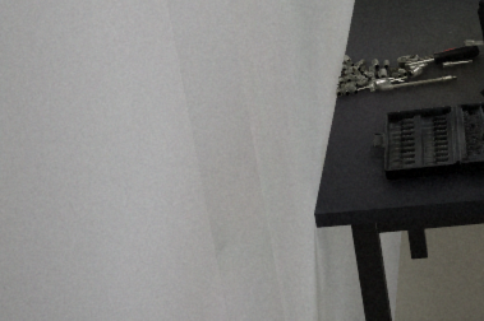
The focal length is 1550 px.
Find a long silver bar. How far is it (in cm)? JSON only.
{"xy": [445, 78], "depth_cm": 284.2}
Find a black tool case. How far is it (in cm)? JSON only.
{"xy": [432, 136], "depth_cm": 262.2}
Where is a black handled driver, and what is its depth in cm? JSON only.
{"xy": [464, 52], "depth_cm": 291.6}
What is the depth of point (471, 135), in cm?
259.5
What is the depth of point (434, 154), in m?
2.56
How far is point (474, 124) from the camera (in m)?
2.64
